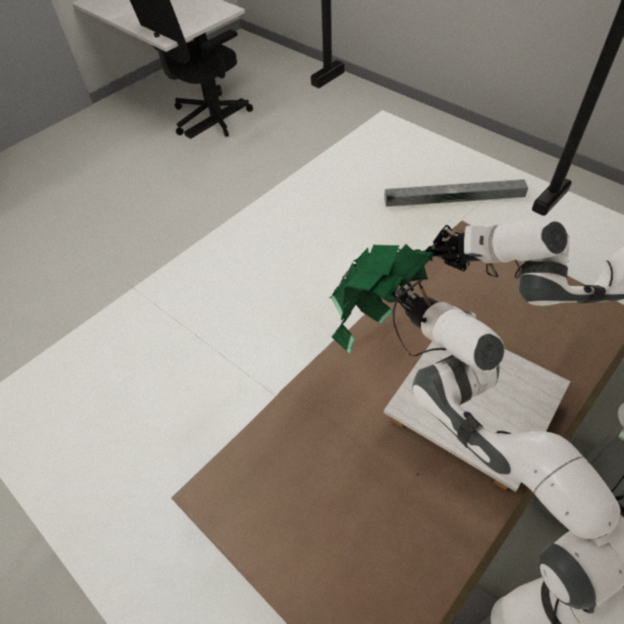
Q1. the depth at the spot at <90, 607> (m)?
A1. 2.10 meters

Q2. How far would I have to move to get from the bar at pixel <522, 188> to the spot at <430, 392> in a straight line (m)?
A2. 1.58 meters

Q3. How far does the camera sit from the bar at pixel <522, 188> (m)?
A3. 2.30 meters

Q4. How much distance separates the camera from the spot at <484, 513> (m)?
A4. 1.52 meters

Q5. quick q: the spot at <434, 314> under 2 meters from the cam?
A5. Yes

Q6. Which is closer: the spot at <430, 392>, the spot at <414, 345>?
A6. The spot at <430, 392>

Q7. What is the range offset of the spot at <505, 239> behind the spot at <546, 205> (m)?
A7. 0.18 meters

